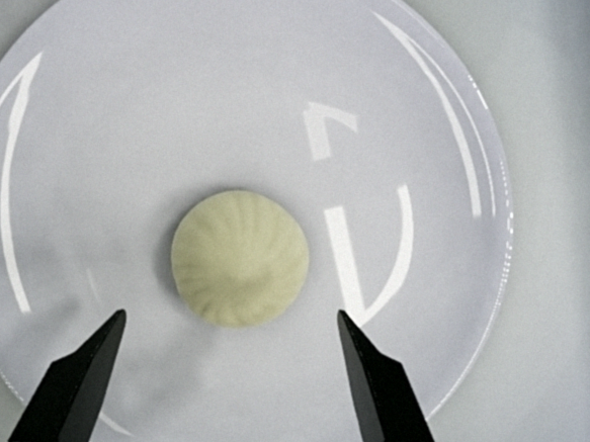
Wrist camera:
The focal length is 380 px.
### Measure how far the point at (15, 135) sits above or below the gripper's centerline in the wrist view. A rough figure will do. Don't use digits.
two inches up

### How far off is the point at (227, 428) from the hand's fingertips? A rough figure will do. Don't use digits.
five inches

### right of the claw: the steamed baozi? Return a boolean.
true

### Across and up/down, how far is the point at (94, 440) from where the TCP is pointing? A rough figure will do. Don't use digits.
three inches to the left, then five inches down

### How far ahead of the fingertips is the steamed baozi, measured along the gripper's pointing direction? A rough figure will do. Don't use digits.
one inch

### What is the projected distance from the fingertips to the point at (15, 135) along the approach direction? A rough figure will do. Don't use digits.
three inches

